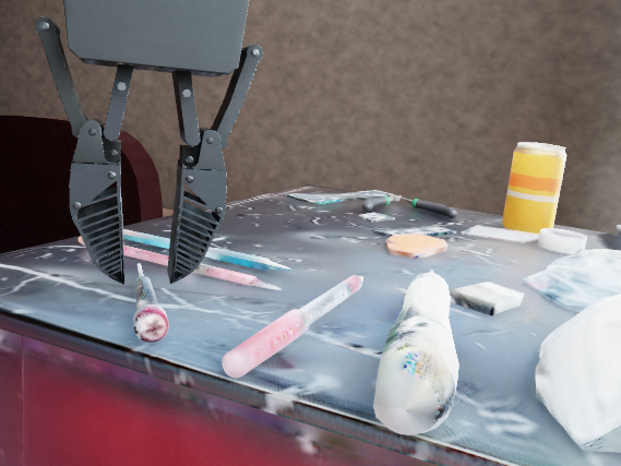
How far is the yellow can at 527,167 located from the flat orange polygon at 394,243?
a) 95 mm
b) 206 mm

b)

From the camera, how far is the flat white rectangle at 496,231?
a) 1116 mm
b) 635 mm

b)

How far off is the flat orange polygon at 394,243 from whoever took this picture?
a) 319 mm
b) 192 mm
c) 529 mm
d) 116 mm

c)

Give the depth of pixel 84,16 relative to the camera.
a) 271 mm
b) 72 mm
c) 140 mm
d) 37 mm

a)

